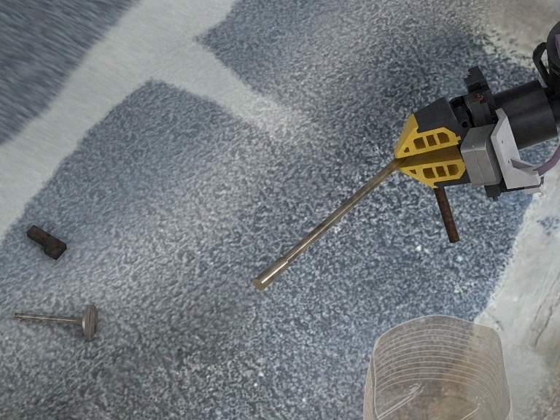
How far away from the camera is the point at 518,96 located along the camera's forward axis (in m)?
1.183

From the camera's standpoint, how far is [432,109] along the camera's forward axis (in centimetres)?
120.9

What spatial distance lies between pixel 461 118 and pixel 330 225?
0.509 ft

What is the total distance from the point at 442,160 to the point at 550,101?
11.0cm

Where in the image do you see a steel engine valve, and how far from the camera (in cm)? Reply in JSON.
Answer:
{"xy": [91, 310], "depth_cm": 132.0}

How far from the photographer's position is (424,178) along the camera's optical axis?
47.66 inches

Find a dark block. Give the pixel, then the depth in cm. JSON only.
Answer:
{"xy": [57, 249], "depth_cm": 138.1}

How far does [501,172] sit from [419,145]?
9.7 centimetres

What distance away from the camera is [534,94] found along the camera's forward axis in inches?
46.44

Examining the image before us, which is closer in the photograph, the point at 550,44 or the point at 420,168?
the point at 550,44

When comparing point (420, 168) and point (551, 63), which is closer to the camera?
point (551, 63)

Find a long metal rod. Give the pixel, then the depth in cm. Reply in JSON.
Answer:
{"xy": [298, 249], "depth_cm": 112.0}

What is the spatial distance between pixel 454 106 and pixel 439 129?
0.177 feet

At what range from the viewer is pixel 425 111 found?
121.0cm

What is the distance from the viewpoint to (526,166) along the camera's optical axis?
3.722 feet

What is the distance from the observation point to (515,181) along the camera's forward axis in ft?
3.700

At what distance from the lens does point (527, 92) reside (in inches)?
46.58

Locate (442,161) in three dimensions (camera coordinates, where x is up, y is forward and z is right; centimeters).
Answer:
(4.4, 119.7, 14.7)

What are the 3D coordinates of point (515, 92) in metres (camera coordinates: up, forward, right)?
(0.105, 1.187, 0.212)
